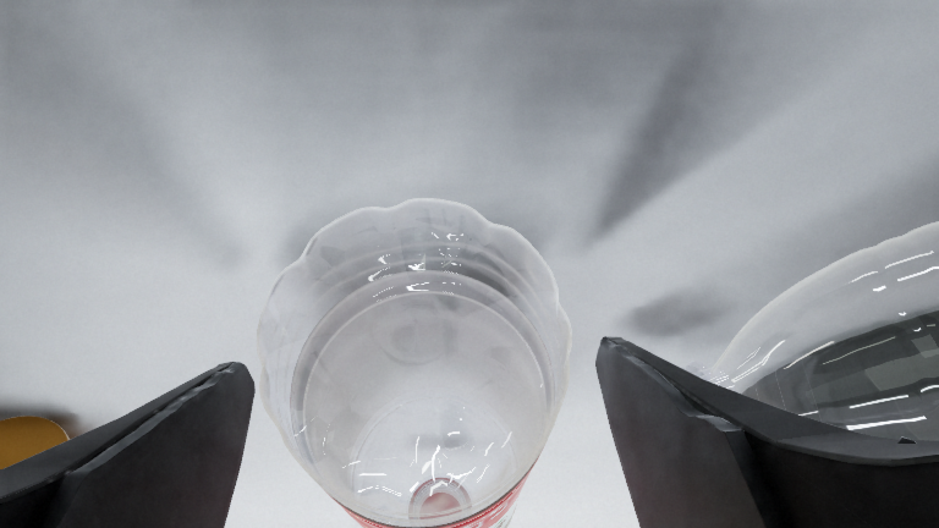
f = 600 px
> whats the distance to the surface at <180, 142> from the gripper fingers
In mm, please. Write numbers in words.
Sixty-six millimetres
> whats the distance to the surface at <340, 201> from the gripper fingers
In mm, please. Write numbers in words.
Thirty-seven millimetres
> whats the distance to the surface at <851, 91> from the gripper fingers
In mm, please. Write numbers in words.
One hundred two millimetres
